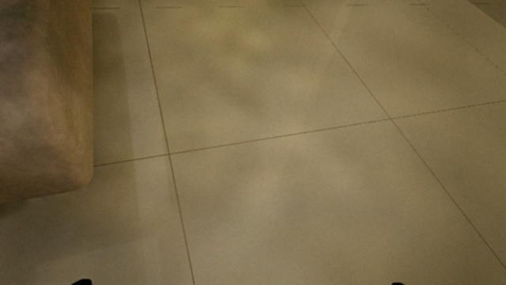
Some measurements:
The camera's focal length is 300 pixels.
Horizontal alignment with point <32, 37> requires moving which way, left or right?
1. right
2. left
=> 2. left
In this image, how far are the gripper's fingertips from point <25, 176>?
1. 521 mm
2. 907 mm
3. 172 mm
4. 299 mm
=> 4. 299 mm
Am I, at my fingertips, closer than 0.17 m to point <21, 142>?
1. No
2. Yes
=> 1. No
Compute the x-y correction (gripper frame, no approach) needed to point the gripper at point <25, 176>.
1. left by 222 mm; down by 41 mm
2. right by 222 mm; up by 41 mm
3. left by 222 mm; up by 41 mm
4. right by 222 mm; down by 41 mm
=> 1. left by 222 mm; down by 41 mm
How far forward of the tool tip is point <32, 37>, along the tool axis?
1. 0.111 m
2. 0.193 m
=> 2. 0.193 m
